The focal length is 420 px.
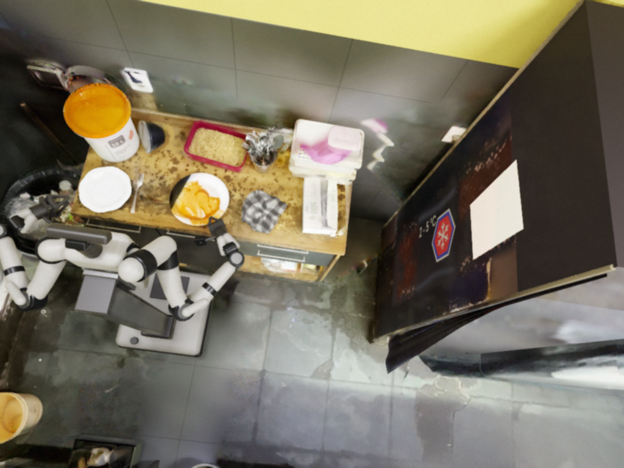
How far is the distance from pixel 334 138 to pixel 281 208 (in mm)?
395

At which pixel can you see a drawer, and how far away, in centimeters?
(260, 254), 207.1 centimeters

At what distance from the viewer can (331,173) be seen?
1909mm

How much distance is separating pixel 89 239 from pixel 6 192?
52.11 inches

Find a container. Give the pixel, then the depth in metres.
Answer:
[306,153], 1.786 metres

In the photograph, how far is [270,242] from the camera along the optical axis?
6.180 feet

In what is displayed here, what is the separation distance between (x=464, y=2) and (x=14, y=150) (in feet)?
7.262

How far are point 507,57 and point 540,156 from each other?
444mm

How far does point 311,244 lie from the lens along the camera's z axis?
1.905m

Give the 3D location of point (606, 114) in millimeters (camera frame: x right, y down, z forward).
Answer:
(700, -284, 990)

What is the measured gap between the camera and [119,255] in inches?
53.15

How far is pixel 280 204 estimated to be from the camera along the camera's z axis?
1.914 metres

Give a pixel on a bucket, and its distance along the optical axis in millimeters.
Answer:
[89, 113], 1659 millimeters

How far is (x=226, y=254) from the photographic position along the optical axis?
172.6cm

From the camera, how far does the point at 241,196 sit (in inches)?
76.15

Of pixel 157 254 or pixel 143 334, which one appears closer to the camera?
pixel 157 254

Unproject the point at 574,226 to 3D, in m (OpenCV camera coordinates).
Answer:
(0.639, -0.017, 1.013)

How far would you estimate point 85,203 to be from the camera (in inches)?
71.16

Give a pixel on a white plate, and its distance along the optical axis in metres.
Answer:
[109, 184], 1.862 metres

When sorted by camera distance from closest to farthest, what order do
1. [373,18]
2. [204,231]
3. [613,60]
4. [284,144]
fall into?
[613,60] < [373,18] < [204,231] < [284,144]

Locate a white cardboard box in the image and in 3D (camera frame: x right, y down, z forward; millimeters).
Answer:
(317, 211), at (26, -103, 1878)

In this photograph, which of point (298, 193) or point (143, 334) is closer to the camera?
point (298, 193)
